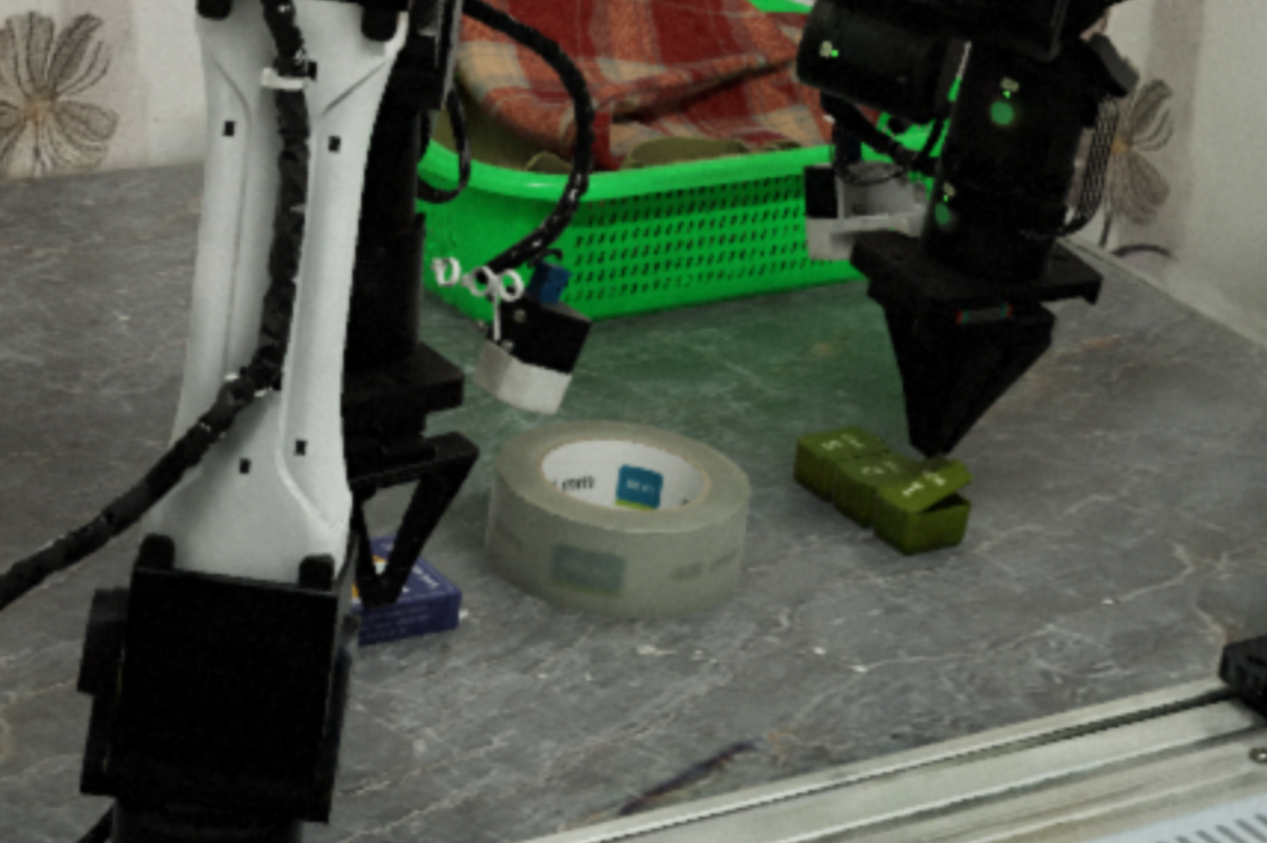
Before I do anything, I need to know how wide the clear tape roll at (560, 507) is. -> Width-wise, the clear tape roll at (560, 507) comes in at 11 centimeters.
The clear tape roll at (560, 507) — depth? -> The clear tape roll at (560, 507) sits 148 centimeters from the camera.
